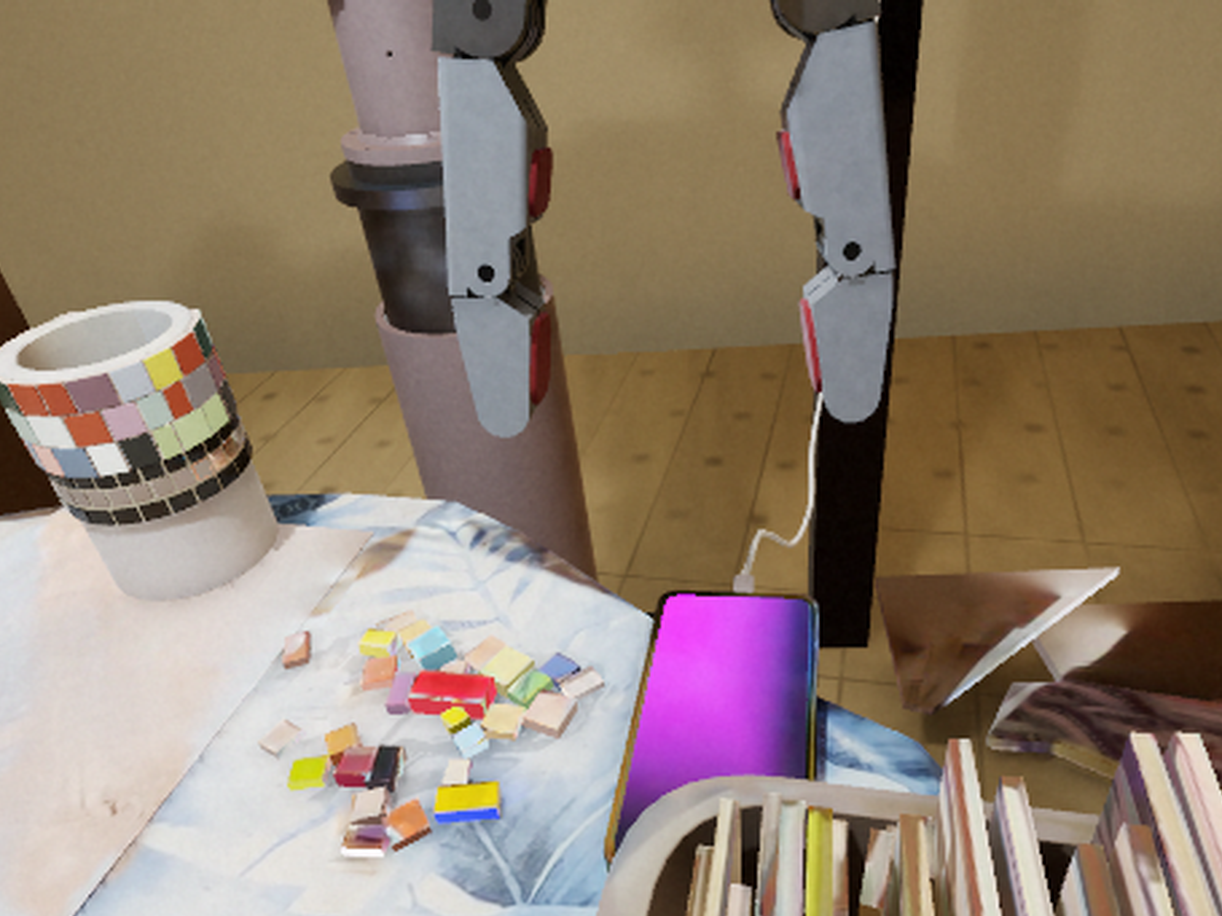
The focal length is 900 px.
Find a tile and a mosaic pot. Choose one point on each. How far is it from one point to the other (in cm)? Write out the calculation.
Tile: pixel (447, 807), depth: about 38.2 cm
Mosaic pot: pixel (162, 484), depth: about 47.8 cm
Difference across the image: about 22.3 cm
Depth difference = 47.8 - 38.2 = 9.6 cm
Straight-line distance = sqrt(difference across the image^2 + depth difference^2) = sqrt(22.3^2 + 9.6^2) = 24.3 cm
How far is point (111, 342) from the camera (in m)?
0.513
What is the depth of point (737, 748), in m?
0.389
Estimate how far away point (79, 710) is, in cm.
45.6
